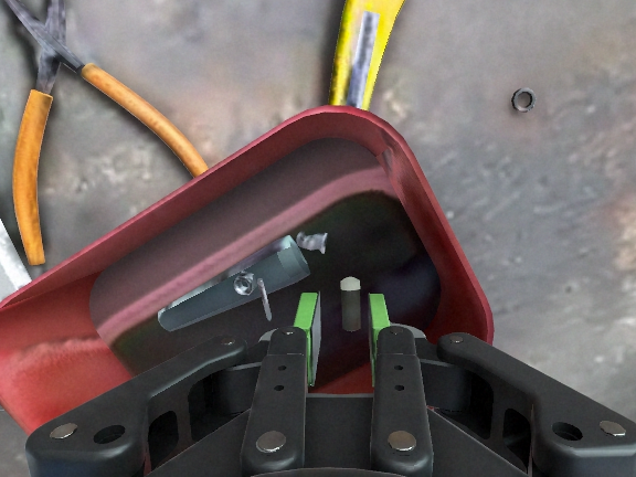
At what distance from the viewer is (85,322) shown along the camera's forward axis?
21.6 centimetres

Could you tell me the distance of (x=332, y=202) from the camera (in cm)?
19.5

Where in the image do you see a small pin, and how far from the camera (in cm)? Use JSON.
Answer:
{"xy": [352, 322], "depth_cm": 20.6}

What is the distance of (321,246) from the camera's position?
0.198 metres

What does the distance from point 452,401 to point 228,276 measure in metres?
0.121

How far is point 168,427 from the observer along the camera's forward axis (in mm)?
115

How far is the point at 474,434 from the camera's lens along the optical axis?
11.6 cm

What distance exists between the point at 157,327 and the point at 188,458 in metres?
0.144

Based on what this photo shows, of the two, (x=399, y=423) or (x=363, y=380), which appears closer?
(x=399, y=423)

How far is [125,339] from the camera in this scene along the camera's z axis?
0.219 m

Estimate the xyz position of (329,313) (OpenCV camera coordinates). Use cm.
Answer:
(0.6, 3.8, 20.7)

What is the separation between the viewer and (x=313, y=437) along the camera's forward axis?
3.46 inches

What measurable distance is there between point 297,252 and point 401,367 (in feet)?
0.336

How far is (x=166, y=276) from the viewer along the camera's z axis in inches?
8.26

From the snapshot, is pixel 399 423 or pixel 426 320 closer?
pixel 399 423

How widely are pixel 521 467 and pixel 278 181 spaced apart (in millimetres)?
147

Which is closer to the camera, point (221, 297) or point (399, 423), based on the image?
point (399, 423)

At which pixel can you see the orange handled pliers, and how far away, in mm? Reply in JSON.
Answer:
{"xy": [22, 179], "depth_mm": 223}

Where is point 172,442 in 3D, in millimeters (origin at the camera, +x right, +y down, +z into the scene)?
(-39, 55, 114)
